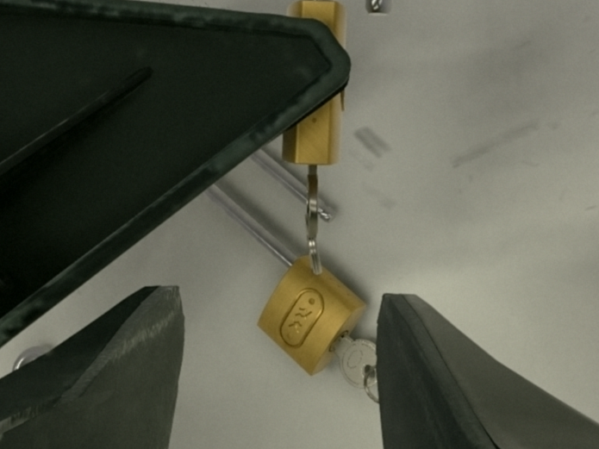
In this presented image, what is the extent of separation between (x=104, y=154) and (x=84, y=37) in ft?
0.07

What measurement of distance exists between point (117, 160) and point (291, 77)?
0.117 ft

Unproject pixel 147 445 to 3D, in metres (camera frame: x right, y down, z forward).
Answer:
(-0.023, 0.033, 0.128)

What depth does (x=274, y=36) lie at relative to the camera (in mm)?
156

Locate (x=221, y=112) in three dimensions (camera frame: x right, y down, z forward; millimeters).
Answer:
(-15, -21, 157)

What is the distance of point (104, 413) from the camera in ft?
0.34

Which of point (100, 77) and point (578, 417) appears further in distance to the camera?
point (100, 77)

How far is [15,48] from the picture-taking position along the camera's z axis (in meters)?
0.15

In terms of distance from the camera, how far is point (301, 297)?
27.0 centimetres

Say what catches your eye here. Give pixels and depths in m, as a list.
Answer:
- brass padlock (291, 312): 0.273 m
- key (314, 196): 0.176 m
- silver keys (365, 350): 0.267 m

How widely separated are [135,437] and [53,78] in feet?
0.23

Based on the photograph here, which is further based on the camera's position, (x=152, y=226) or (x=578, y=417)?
(x=152, y=226)

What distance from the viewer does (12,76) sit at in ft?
0.51

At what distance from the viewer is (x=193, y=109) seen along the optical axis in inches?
6.18

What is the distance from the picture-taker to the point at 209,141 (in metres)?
0.16

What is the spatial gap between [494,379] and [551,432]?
0.053 feet

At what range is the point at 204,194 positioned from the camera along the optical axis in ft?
0.96
